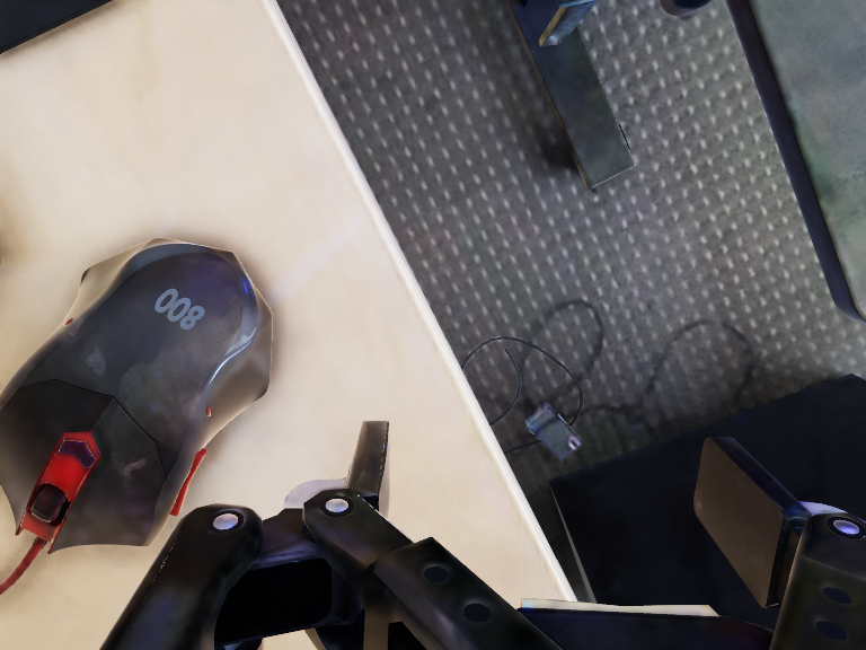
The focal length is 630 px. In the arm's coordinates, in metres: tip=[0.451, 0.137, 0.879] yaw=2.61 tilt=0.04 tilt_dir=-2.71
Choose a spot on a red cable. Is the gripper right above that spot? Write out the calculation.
Red cable: at (27, 561)
Going straight down, the gripper lands at: (439, 220)
Gap right in the picture ≈ -0.172 m
Gap up in the picture ≈ -0.076 m
Picture right, in the arm's axes = (cos(yaw), sin(yaw)) = (cos(2.61), sin(2.61)) = (-0.862, 0.507)
Picture up, in the arm's axes = (-sin(yaw), cos(yaw)) = (-0.507, -0.862)
Move = gap right · picture right + gap up · picture up = -0.172 · (-0.862, 0.507) + (-0.076) · (-0.507, -0.862) = (0.187, -0.022) m
Goal = tip + move = (0.451, 0.137) + (0.187, -0.022) = (0.638, 0.115) m
Length of the move = √(0.187² + (-0.022)²) = 0.188 m
Lined up (within 0.02 m)? 0.188 ≥ 0.02, so no
